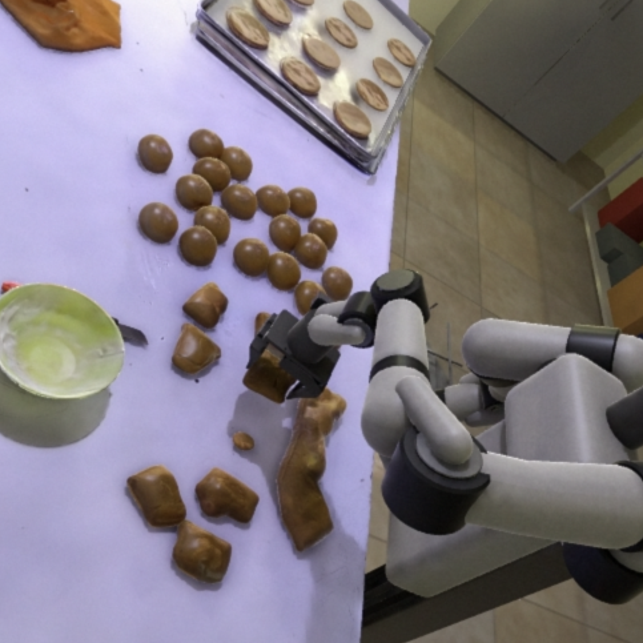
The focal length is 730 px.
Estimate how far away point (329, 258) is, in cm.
134.1
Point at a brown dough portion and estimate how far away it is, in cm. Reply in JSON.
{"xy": [238, 501], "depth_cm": 93.7}
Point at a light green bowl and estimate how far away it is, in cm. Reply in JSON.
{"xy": [81, 342], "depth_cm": 92.8}
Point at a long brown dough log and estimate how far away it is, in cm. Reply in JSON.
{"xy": [301, 499], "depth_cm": 98.7}
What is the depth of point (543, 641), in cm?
253.4
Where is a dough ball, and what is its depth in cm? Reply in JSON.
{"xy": [281, 233], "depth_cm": 125.3}
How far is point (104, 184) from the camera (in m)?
1.106
